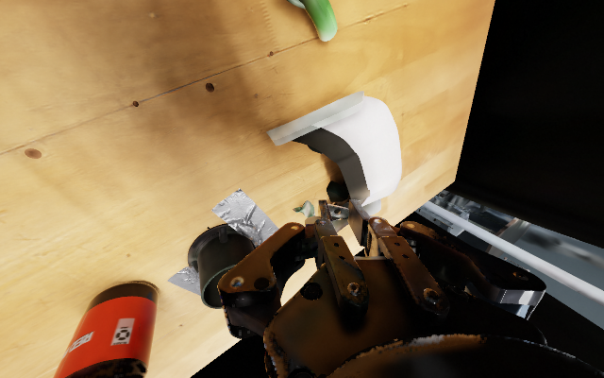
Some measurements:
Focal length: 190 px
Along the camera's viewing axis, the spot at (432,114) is 392 millimeters out.
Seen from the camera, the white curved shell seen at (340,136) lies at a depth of 236 millimeters.
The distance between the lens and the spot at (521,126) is 428 millimeters.
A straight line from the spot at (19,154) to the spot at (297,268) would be 252 millimeters long.
